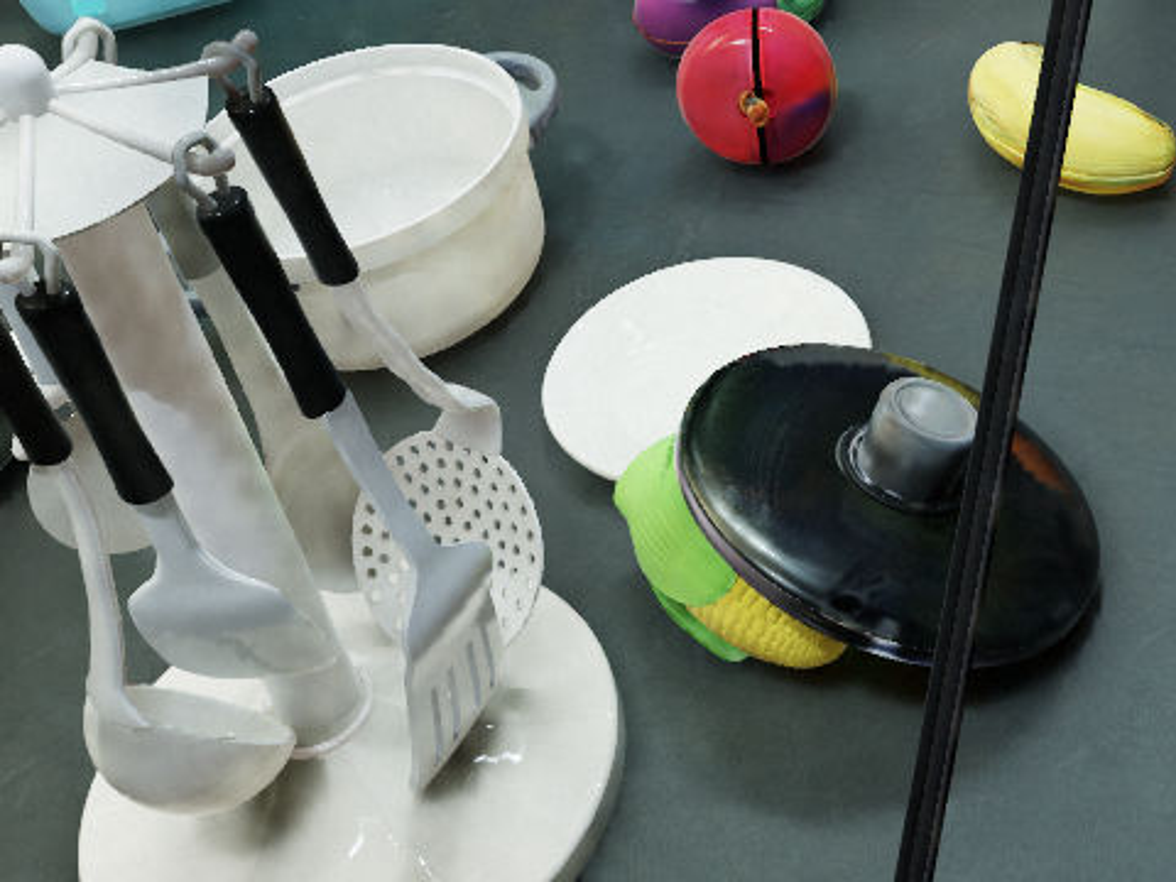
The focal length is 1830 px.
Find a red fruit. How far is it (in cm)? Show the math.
Position in the image: (731, 113)
Opposite edges: (713, 20), (727, 159)
Size in the image = sqrt((727 - 713)^2 + (159 - 20)^2) = 140 px
Actual size ≈ 4.6 cm
Depth = focal length * actual size / size in the image = 1830 * 4.6 / 140 = 60.1 cm
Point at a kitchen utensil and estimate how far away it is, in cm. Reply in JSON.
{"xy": [253, 111], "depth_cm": 35.5}
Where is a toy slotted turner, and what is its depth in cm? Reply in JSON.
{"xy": [439, 650], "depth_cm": 40.1}
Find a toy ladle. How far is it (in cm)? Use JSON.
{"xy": [197, 777], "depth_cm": 40.0}
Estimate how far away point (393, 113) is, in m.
0.636
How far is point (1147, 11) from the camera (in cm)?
66.0
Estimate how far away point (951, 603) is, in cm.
7.6
